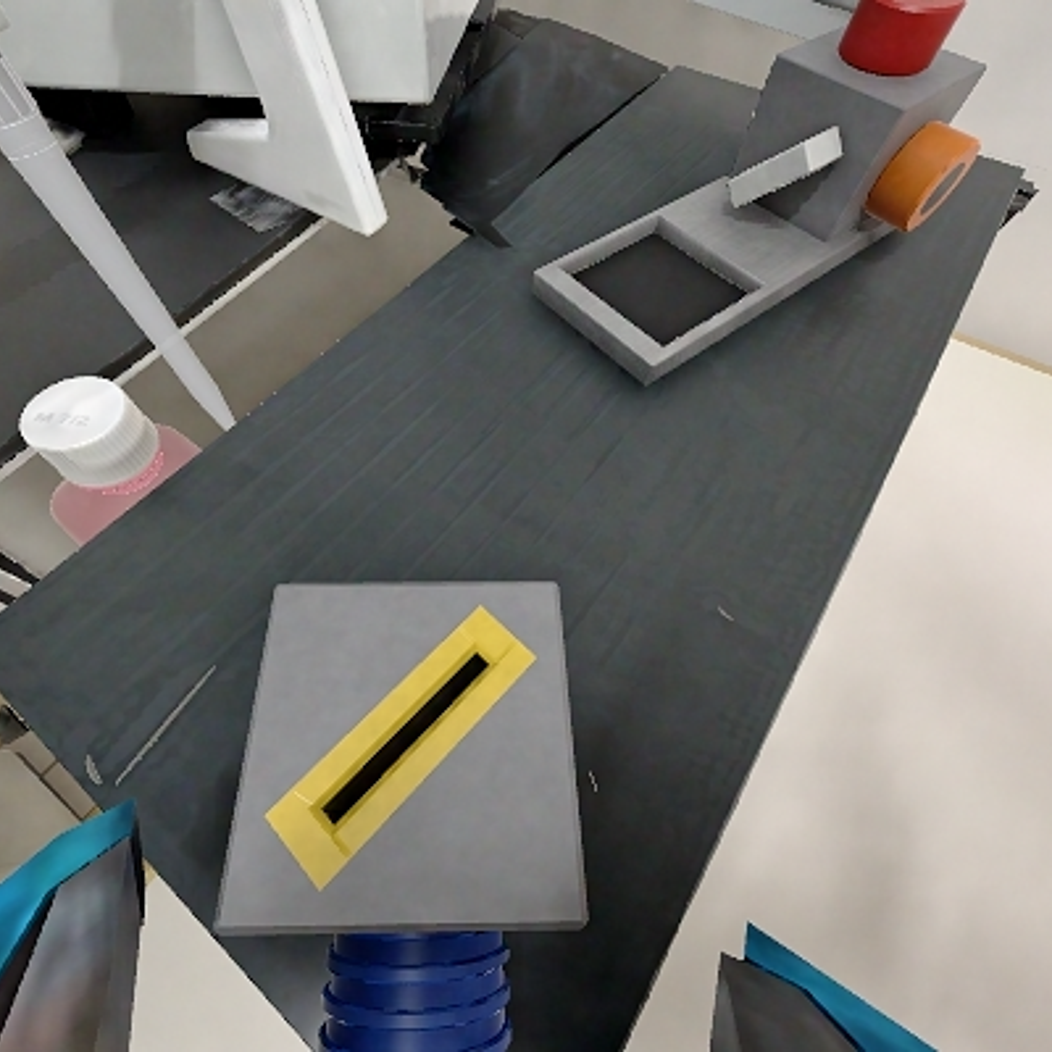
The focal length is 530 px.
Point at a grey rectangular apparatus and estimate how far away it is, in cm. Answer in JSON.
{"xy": [835, 167], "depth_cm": 26.4}
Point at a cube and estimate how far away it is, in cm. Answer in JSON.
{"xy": [440, 769], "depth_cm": 11.1}
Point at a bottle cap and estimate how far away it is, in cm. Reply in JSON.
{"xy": [88, 435], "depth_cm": 20.7}
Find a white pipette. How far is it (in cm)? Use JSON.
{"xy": [3, 111], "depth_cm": 16.0}
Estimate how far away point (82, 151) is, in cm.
36.2
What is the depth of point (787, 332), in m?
0.274
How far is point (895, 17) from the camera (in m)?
0.230
